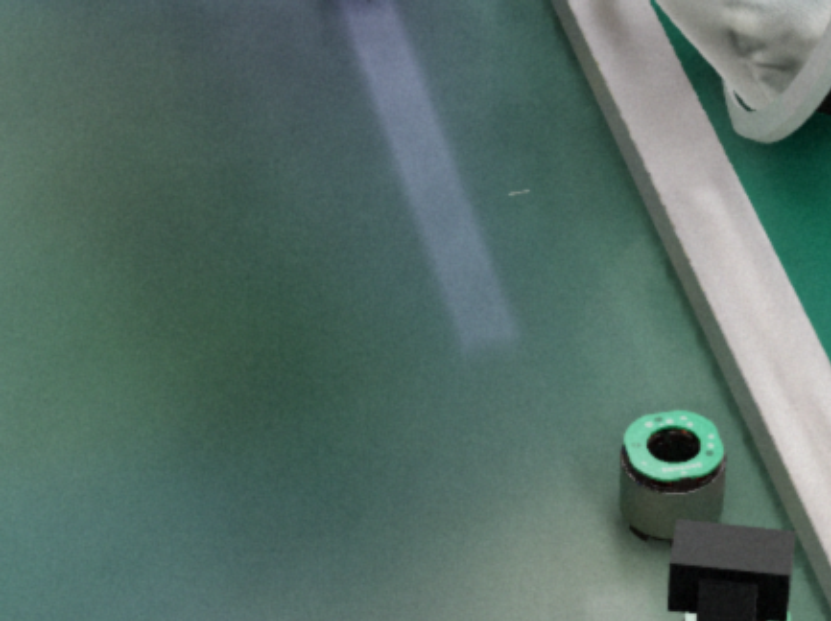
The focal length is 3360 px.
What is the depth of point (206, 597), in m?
1.406
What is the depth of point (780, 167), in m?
1.593
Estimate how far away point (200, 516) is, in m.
1.441
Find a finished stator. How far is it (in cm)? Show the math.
Pixel: (680, 451)
Edge pixels: (620, 479), (724, 479)
Size in the image = 724 − 620 = 104 px
True size ≈ 4.4 cm
Distance from the camera = focal length × true size ÷ size in the image = 3360 × 4.4 ÷ 104 = 142.2 cm
